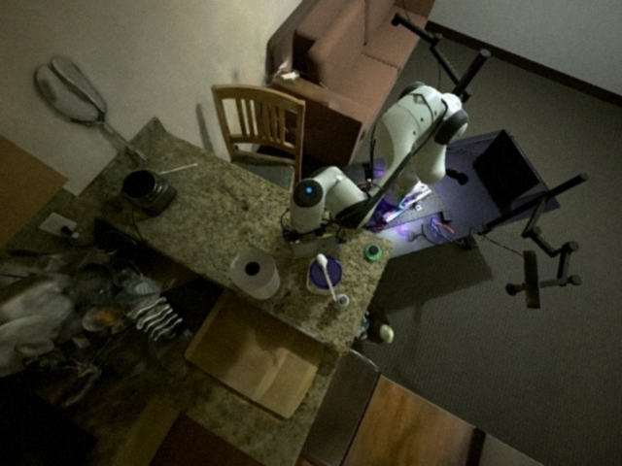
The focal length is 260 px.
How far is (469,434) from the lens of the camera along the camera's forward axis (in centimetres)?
175.8

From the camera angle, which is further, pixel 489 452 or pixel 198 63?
pixel 489 452

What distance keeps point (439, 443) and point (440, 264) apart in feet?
4.002

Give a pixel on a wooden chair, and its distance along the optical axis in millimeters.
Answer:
(269, 168), 1613 millimeters

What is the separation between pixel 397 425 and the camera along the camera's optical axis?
5.739ft

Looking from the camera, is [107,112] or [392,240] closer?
[107,112]

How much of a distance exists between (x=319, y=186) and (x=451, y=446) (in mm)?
2087

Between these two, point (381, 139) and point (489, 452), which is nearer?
point (381, 139)

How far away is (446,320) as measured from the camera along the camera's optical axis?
1.998m

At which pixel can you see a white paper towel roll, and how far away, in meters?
(254, 270), 0.895 meters

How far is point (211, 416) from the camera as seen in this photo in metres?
0.984

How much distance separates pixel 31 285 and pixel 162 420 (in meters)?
0.965

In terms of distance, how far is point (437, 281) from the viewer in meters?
2.099

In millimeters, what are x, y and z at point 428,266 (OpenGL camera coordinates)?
(951, -272, -2135)

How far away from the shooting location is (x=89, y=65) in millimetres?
860

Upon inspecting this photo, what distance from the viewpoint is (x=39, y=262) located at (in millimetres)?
945

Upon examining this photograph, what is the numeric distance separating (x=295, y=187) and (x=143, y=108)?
0.933 metres

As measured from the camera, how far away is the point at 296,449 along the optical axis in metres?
0.966

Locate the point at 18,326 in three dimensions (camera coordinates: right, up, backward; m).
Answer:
(-0.942, -0.303, -0.849)

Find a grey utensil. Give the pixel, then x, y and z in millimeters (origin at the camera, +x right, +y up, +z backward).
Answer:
(66, 104), at (-778, 410, -837)
